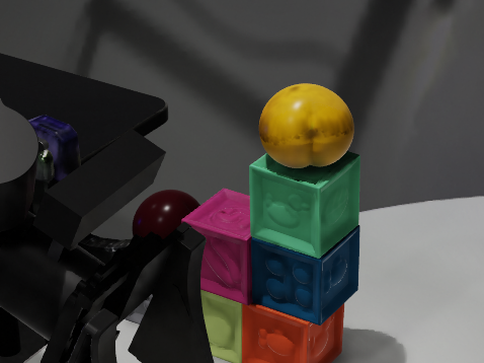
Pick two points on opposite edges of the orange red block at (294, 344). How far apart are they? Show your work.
Physical size ≈ 7.4 cm
Edge pixels: (242, 344), (342, 345)
Size in pixels = √((342 - 242)² + (345 - 344)²) = 100 px
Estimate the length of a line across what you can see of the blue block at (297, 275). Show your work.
Physical size ≈ 7.6 cm
Edge pixels: (252, 277), (358, 274)
Size in pixels = √((358 - 252)² + (277 - 274)²) = 106 px
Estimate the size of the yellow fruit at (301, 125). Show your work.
Physical size ≈ 6.1 cm
Edge pixels: (259, 125), (354, 125)
Size in pixels = 354 - 259 = 95 px
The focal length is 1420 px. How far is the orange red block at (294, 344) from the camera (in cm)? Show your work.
Distance from the camera = focal length × physical size / size in pixels = 1420 × 7.4 / 100 = 105.1 cm
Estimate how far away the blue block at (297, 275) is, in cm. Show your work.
Distance from the camera = focal length × physical size / size in pixels = 1420 × 7.6 / 106 = 101.8 cm
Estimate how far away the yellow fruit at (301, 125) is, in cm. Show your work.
Distance from the camera = focal length × physical size / size in pixels = 1420 × 6.1 / 95 = 91.2 cm
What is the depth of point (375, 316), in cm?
107.7
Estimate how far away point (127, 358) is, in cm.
102.5
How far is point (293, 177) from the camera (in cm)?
92.4
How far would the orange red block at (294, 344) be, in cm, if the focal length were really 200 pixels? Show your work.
Distance from the camera = focal length × physical size / size in pixels = 200 × 7.4 / 100 = 14.8 cm
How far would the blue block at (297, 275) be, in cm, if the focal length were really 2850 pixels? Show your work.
Distance from the camera = focal length × physical size / size in pixels = 2850 × 7.6 / 106 = 204.3 cm
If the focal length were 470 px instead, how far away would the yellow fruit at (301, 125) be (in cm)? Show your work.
Distance from the camera = focal length × physical size / size in pixels = 470 × 6.1 / 95 = 30.2 cm
